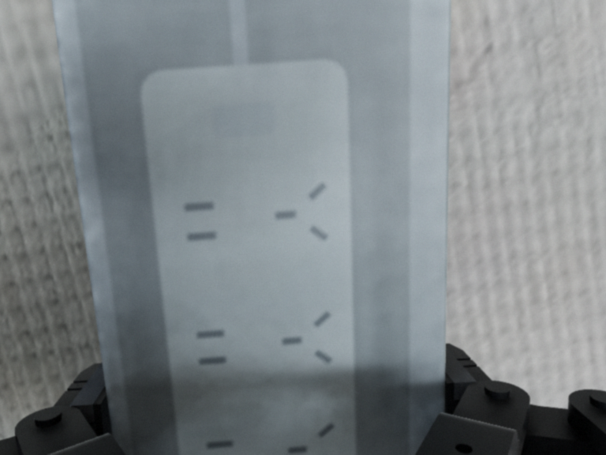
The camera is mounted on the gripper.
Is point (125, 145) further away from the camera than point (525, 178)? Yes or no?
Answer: no
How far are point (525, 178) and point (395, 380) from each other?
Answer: 15.3 centimetres
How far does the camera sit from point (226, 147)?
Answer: It's roughly 9.8 centimetres from the lens.
